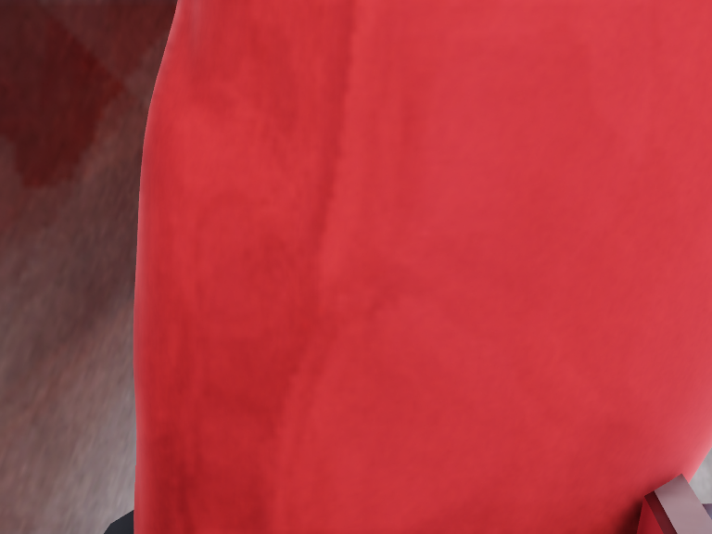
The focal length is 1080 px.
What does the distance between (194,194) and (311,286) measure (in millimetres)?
15

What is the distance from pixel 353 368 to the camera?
101 mm

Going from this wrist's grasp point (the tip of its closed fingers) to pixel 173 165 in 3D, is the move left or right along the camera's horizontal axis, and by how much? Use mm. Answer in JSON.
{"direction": "left", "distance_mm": 27}

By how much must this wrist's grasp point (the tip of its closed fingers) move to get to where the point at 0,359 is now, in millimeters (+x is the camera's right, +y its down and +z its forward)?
(-67, -24, 26)

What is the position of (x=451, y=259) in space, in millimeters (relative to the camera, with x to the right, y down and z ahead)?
(9, -1, 99)

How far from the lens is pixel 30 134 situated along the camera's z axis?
17.6 centimetres

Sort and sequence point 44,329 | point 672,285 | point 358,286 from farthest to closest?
point 44,329 > point 672,285 > point 358,286

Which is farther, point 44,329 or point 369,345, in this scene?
point 44,329

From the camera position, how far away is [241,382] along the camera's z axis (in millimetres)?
103

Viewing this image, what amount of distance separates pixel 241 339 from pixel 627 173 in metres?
0.04

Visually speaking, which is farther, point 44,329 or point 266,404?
point 44,329

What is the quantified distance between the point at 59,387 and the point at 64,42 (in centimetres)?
6.1

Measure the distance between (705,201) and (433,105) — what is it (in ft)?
0.12

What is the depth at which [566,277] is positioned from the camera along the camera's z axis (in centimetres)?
10.8

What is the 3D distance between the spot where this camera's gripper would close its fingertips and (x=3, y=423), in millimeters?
75

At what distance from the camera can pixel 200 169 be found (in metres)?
0.10

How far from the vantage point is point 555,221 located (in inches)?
4.10

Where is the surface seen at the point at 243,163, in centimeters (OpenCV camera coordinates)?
(-1.0, -0.9, 9.9)

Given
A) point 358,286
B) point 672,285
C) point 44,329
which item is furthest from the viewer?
point 44,329

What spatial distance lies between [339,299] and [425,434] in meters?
0.02

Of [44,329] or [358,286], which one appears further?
[44,329]

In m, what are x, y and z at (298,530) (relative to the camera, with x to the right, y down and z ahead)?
(-0.006, 0.026, 0.107)

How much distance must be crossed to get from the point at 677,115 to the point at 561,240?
0.02 m

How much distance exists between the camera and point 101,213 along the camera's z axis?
203mm

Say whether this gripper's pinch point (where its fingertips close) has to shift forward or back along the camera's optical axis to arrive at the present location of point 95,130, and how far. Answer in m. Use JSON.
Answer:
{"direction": "forward", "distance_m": 0.046}

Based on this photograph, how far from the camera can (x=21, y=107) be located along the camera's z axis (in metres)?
0.17

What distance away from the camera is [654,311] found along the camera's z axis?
0.387 ft
